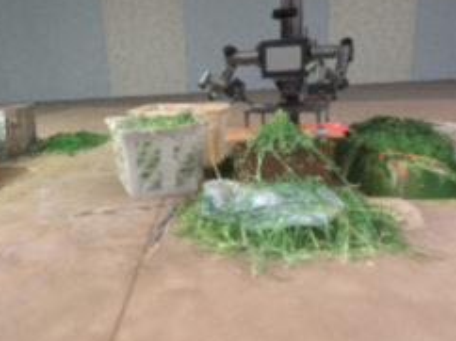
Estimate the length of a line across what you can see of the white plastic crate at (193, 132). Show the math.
Physical size ≈ 34.1 cm
Edges: (158, 128), (164, 193)
Size in pixels = √((164 - 158)² + (193 - 128)²) = 65 px
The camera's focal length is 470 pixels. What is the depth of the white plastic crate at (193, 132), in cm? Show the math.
Distance from the camera = focal length · physical size / size in pixels = 470 · 34.1 / 65 = 246.6 cm
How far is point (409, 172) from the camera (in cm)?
215.1
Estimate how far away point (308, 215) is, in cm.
179.7
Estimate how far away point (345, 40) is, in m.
2.80
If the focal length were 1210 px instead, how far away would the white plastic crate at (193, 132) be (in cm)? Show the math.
Distance from the camera = focal length · physical size / size in pixels = 1210 · 34.1 / 65 = 634.8 cm
